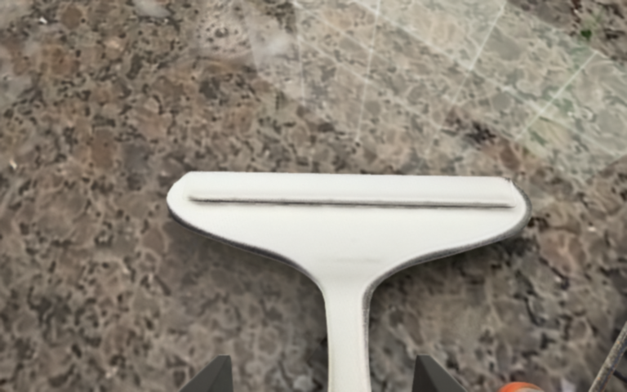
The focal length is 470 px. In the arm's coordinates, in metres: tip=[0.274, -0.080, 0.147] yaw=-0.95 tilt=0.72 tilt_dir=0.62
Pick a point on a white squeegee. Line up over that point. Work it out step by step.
White squeegee: at (290, 214)
Spot straight below the gripper: (322, 366)
Offset right in the picture ≈ -0.013 m
Offset up in the picture ≈ 0.054 m
Picture right, in the arm's axes = (cos(yaw), sin(yaw)) = (cos(-0.95), sin(-0.95)) = (0.582, -0.813)
Picture up, in the arm's axes = (-sin(yaw), cos(yaw)) = (0.813, 0.582)
Move = offset right * picture right + offset up * picture up = -0.013 * (0.582, -0.813) + 0.054 * (0.813, 0.582) = (0.036, 0.042) m
Goal = tip + move = (0.274, -0.080) + (0.036, 0.042) = (0.310, -0.038) m
Distance to move = sqrt(0.036^2 + 0.042^2) = 0.055 m
Lined up to begin with (within 0.02 m)? 0.055 >= 0.02, so no
